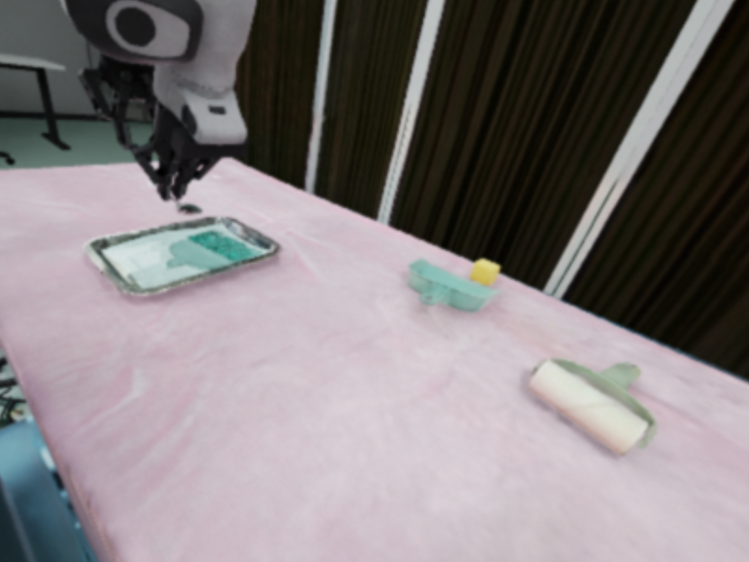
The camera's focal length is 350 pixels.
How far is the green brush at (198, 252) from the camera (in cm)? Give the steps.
Physical size ~ 13.0 cm
Edge pixels: (166, 262), (240, 241)
Apparent size = sqrt((240 - 166)**2 + (262 - 241)**2) = 77 px
Distance = focal length * physical size / apparent size = 350 * 13.0 / 77 = 59.1 cm
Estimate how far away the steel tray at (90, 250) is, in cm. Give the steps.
Physical size ~ 26.0 cm
Edge pixels: (99, 270), (271, 239)
Apparent size = sqrt((271 - 99)**2 + (270 - 239)**2) = 175 px
Distance = focal length * physical size / apparent size = 350 * 26.0 / 175 = 52.0 cm
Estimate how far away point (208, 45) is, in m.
0.370
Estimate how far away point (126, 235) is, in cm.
55.9
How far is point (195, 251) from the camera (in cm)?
56.0
